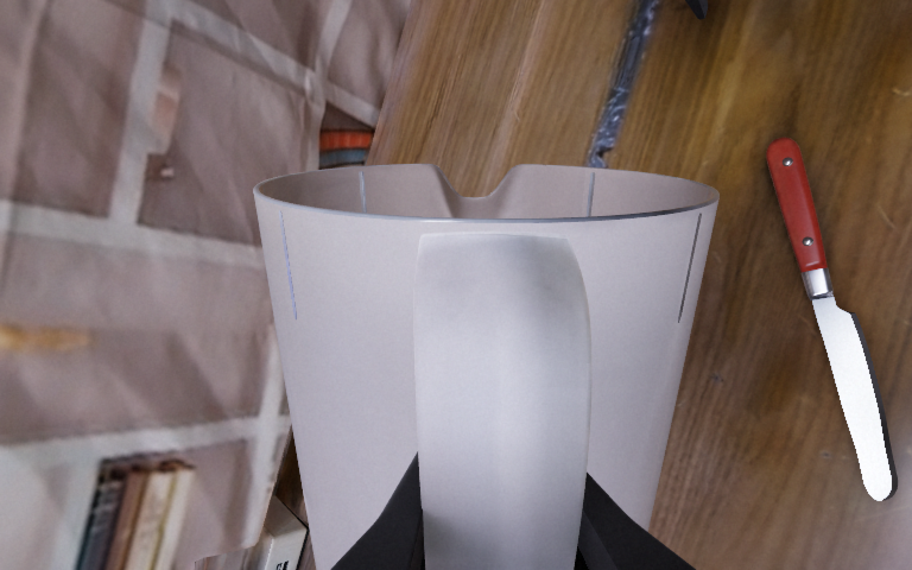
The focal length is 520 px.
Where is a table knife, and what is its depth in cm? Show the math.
Location: (857, 399)
Edge pixels: (781, 138), (891, 497)
Span in pixels = sqrt((891 - 781)^2 + (497 - 138)^2) = 375 px
Real span: about 21.1 cm
Depth = focal length * real span / span in pixels = 520 * 21.1 / 375 = 29.3 cm
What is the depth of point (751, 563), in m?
0.313
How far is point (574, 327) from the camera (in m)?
0.095
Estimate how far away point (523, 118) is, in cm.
45.1
